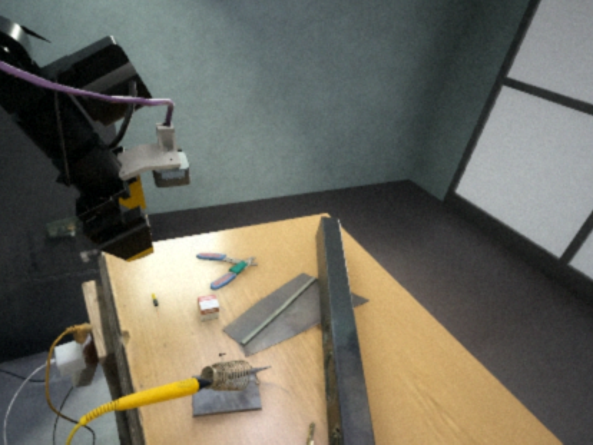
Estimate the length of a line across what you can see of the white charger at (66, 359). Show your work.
True size ≈ 5.9 cm
Endpoints: (62, 345), (71, 373)
Size in the image = √((71 - 62)² + (373 - 345)²) = 29 px
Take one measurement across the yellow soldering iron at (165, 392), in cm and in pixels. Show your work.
True size ≈ 13.4 cm
Endpoints: (119, 404), (213, 381)
Size in the image = √((213 - 119)² + (404 - 381)²) = 97 px
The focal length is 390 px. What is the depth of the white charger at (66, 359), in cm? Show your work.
Depth = focal length · true size / size in the image = 390 · 5.9 / 29 = 79.3 cm
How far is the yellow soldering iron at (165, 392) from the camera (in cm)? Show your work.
Depth = focal length · true size / size in the image = 390 · 13.4 / 97 = 53.9 cm
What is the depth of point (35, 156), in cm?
138.5
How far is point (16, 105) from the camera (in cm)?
34.1
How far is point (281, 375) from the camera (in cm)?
68.2
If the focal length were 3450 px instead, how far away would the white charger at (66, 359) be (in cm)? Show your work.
Depth = focal length · true size / size in the image = 3450 · 5.9 / 29 = 701.9 cm
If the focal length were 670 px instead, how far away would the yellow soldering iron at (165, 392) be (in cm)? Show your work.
Depth = focal length · true size / size in the image = 670 · 13.4 / 97 = 92.6 cm
